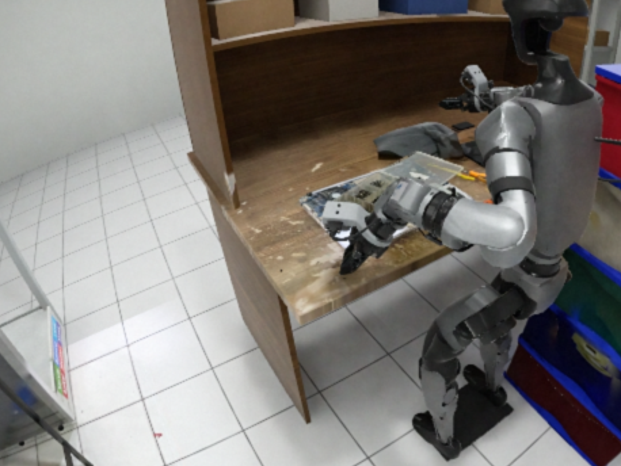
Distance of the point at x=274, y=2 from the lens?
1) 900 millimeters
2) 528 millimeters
1) 900 millimeters
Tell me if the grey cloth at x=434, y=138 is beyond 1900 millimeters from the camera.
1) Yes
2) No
2) No
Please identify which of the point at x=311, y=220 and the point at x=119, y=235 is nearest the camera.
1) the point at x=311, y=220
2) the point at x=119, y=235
1) the point at x=311, y=220
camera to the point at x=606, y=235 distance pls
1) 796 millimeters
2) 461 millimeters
1) 796 millimeters
